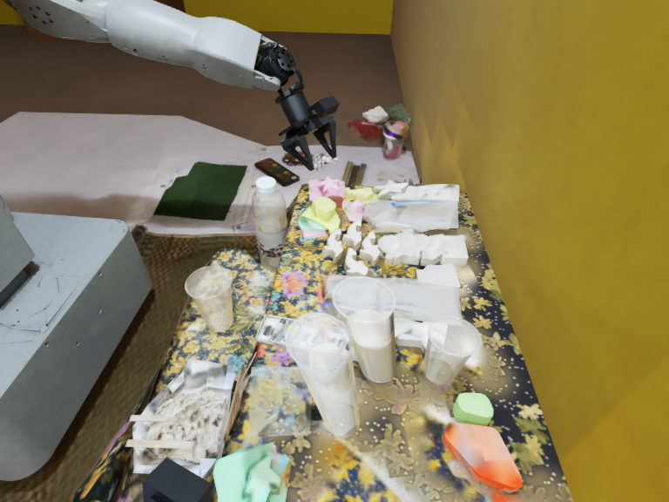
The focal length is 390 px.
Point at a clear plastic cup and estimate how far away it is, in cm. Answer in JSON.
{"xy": [209, 298], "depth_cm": 67.6}
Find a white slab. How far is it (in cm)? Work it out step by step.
Location: (432, 193)
Endpoints: (418, 188), (459, 195)
Span in pixels = √((459 − 418)² + (195 − 188)²) = 42 px
Physical span ≈ 9.0 cm
Distance = focal length × physical span / span in pixels = 390 × 9.0 / 42 = 83.6 cm
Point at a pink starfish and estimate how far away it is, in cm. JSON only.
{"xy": [314, 186], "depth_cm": 90.8}
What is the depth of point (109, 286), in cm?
84.2
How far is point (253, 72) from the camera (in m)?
0.795
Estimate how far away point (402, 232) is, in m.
0.789
